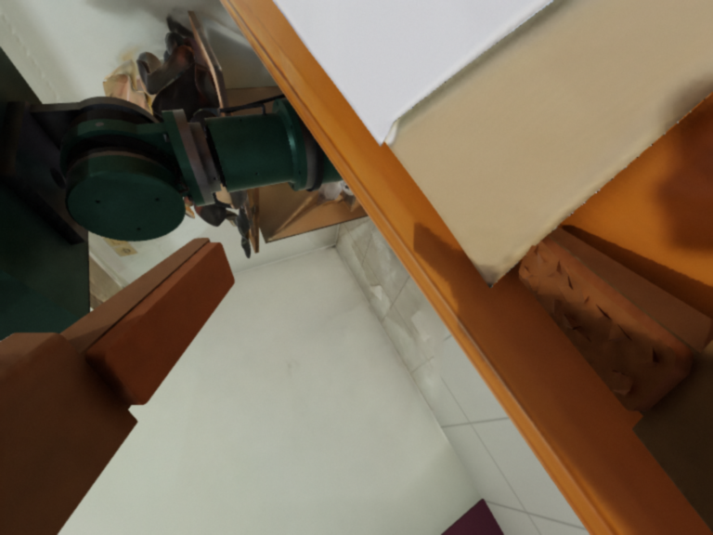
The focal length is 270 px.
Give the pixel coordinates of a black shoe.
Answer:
(195,77)

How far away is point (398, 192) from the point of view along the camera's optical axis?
0.127 meters

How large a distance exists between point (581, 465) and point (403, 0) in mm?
145

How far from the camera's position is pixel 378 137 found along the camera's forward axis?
0.334 feet

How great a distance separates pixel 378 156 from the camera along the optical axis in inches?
5.22

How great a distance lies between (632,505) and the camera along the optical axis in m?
0.075

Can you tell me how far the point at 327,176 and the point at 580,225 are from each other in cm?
41.0

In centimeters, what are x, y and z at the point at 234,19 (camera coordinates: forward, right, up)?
(30.8, -13.8, 28.1)

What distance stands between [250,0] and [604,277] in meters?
0.323

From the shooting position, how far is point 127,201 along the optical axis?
30.8cm

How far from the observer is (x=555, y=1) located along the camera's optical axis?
46 mm

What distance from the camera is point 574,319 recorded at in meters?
0.049

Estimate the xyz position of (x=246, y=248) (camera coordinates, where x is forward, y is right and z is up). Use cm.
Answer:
(133.6, -54.0, 9.3)

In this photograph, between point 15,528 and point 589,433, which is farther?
point 589,433

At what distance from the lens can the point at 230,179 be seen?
0.378 m

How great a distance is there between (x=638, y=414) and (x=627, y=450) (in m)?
0.013

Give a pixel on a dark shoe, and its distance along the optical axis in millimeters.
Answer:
(217, 213), 1145 millimeters

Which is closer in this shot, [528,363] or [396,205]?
[528,363]

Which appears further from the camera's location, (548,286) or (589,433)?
(589,433)
